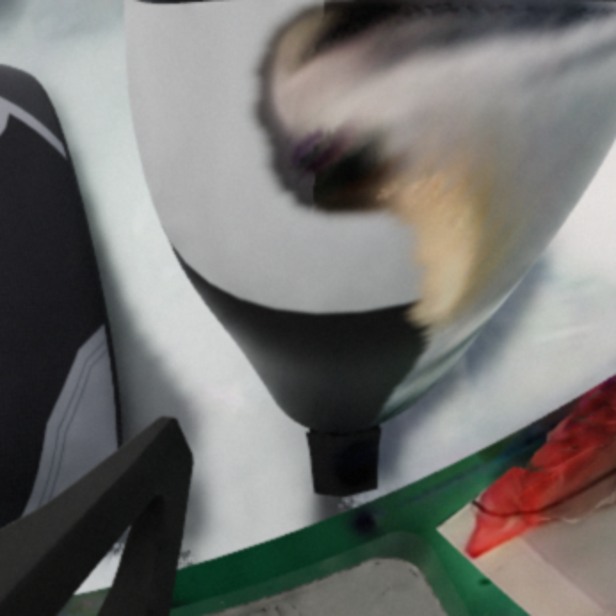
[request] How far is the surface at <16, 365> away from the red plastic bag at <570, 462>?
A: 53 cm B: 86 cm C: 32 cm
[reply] A
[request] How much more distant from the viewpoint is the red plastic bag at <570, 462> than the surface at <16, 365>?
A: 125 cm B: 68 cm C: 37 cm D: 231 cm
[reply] C
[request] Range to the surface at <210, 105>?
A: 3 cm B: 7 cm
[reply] B
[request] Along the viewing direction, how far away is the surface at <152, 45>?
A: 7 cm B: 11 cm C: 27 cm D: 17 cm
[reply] A
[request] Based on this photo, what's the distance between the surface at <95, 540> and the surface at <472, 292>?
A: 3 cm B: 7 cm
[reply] B
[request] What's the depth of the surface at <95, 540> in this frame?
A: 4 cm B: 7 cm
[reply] B
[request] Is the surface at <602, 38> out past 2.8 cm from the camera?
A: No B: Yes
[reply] B
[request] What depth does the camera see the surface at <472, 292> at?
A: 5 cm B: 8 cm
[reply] B
